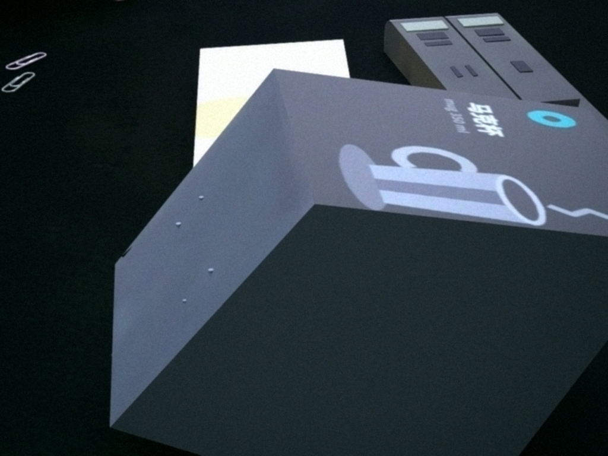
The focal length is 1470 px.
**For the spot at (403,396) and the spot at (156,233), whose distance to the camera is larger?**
That's the spot at (156,233).

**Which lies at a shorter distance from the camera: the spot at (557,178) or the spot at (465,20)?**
The spot at (557,178), I think.

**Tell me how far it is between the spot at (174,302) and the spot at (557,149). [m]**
They're about 0.123 m apart.

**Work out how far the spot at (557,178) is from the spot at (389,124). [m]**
About 0.053 m apart.

